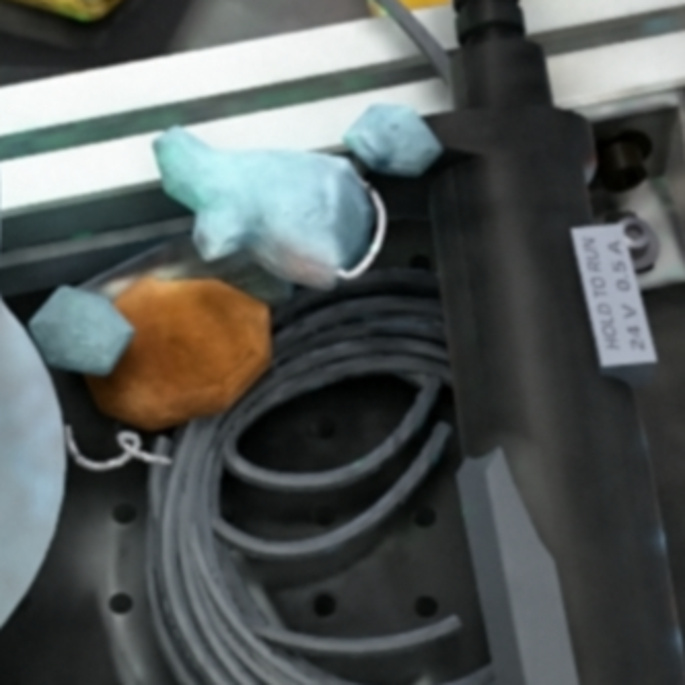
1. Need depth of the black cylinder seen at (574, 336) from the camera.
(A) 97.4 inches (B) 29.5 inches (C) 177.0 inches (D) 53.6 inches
(B)
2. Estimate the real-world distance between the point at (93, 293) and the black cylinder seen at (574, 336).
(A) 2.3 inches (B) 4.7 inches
(B)
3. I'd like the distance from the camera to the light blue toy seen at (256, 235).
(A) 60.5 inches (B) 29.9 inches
(B)
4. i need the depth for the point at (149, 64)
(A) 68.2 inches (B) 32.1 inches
(B)
